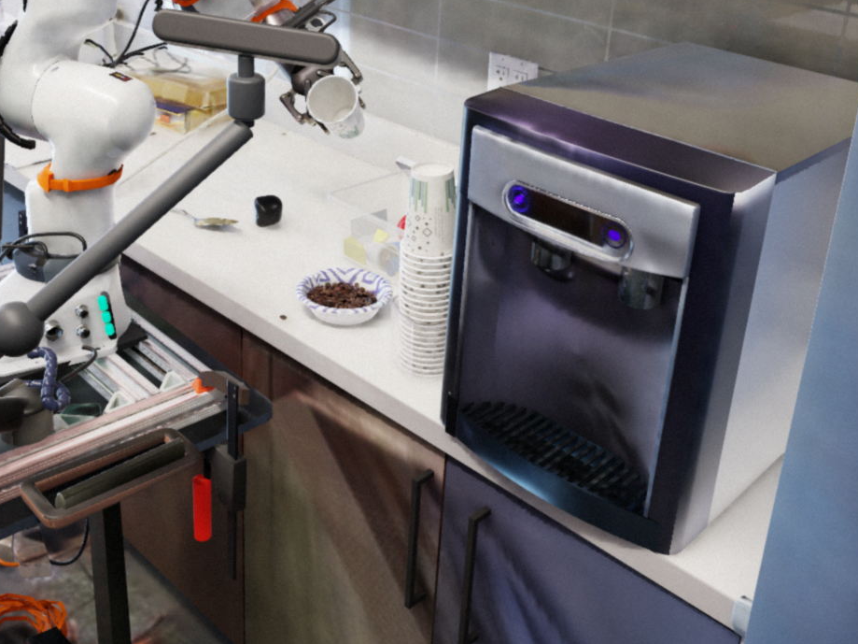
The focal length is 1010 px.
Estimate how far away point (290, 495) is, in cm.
164.5
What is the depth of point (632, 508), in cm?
113.3
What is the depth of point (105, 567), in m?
1.55
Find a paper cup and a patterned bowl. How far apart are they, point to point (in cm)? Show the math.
Paper cup: pixel (340, 94), depth ≈ 174.6 cm
Patterned bowl: pixel (372, 284), depth ≈ 162.7 cm
Gap in the image plane ≈ 32.3 cm
Depth gap = 174.6 - 162.7 = 11.9 cm
Straight-line distance = √(gap in the image plane² + depth gap²) = √(32.3² + 11.9²) = 34.4 cm
